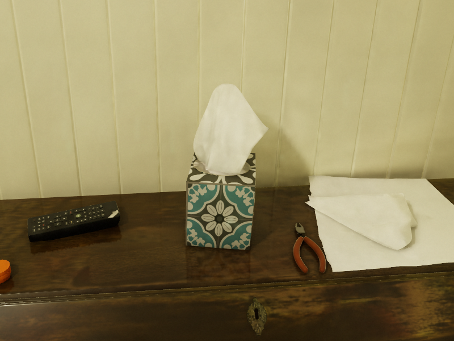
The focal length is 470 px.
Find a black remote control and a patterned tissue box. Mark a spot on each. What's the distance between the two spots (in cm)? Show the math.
Black remote control: pixel (102, 212), depth ≈ 86.6 cm
Patterned tissue box: pixel (213, 183), depth ≈ 76.4 cm
Gap across the image ≈ 21.0 cm
Depth gap = 86.6 - 76.4 = 10.2 cm
Straight-line distance = sqrt(gap across the image^2 + depth gap^2) = sqrt(21.0^2 + 10.2^2) = 23.3 cm
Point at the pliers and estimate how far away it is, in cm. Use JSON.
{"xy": [298, 229], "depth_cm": 84.9}
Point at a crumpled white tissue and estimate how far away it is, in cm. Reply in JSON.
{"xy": [364, 212], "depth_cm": 87.5}
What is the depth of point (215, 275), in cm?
75.5
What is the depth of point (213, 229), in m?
0.80
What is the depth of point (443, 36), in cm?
91.9
